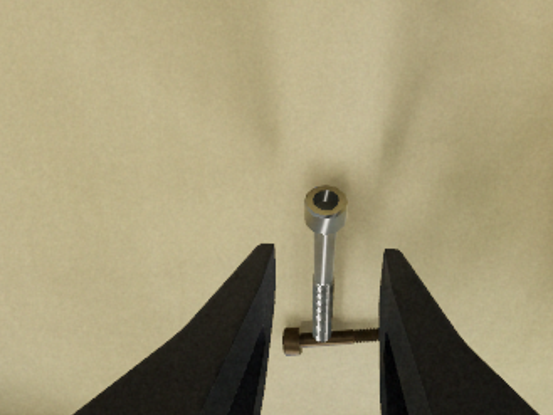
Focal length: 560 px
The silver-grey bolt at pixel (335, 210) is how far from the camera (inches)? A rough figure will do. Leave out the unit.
5
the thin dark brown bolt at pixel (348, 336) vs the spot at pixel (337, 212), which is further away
thin dark brown bolt at pixel (348, 336)
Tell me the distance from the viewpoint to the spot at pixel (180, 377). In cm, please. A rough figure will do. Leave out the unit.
7
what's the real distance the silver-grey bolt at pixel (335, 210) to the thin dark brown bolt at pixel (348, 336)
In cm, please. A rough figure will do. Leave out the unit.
5
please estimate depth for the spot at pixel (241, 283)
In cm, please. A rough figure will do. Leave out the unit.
9
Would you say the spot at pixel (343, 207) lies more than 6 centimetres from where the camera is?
Yes
